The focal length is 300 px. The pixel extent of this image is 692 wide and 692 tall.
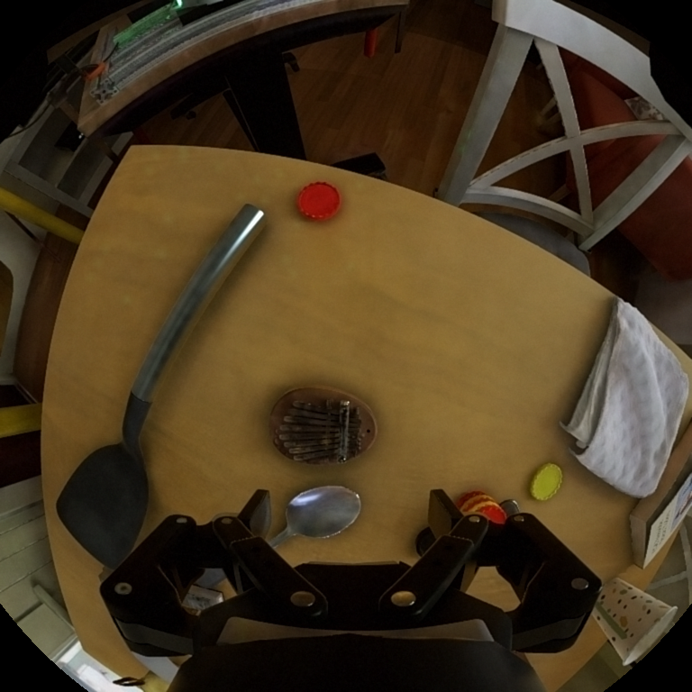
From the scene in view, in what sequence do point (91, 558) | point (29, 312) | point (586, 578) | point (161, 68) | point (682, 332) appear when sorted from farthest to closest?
point (29, 312) > point (682, 332) > point (161, 68) > point (91, 558) > point (586, 578)

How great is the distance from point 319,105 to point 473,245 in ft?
4.171

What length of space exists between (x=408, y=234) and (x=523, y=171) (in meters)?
1.255

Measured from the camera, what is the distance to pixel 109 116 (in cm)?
26.5

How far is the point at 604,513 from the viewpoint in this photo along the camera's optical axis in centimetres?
19.1

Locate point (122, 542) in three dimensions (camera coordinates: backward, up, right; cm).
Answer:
(-16.5, -17.0, -19.3)

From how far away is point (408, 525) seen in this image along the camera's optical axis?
19.5cm

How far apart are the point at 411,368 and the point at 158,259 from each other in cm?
22.1

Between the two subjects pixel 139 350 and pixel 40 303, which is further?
pixel 40 303

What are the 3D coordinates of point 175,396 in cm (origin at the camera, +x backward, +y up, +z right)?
(-20.2, -3.9, -13.2)

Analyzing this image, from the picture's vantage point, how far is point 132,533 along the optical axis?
0.563 ft

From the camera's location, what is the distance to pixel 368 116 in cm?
99.1

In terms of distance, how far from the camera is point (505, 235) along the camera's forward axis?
20.4 centimetres

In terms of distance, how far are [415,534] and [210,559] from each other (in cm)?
16.4

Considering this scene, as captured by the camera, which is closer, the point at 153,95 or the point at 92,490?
the point at 92,490

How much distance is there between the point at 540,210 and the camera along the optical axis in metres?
0.436

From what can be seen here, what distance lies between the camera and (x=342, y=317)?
20.3 cm
